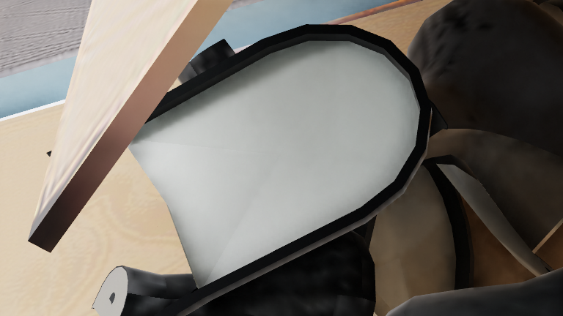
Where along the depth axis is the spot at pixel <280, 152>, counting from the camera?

Roughly 25.2 cm.

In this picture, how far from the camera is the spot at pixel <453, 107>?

The spot at pixel <453, 107> sits about 26.2 cm away.

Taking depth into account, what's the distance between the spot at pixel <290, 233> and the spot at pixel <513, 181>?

I get 6.7 cm.

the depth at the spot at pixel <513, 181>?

28.7 cm from the camera.

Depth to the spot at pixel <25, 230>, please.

It's roughly 38.3 cm from the lens.

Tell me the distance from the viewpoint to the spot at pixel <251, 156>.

It's 25.2 cm away.

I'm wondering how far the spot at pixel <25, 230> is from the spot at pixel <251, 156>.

Close to 15.2 cm.

